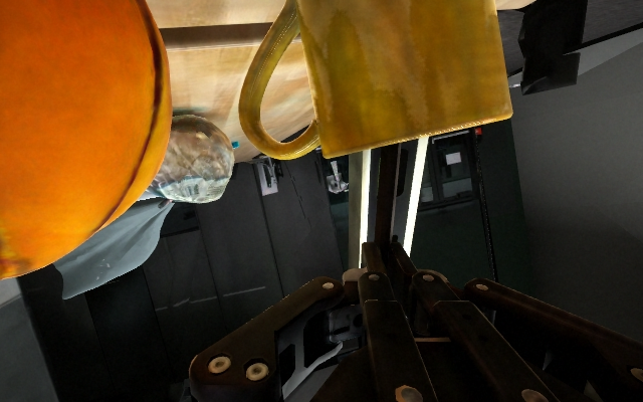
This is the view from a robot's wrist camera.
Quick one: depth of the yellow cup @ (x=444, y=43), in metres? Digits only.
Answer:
0.106
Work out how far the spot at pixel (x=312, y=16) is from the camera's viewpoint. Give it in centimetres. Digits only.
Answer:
12.4
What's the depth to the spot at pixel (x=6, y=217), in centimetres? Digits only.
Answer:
7.0
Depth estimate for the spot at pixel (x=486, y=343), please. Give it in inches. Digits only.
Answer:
3.1
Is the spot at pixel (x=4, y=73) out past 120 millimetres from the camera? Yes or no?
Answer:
No.
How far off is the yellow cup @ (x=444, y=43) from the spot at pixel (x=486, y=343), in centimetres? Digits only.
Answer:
9.5
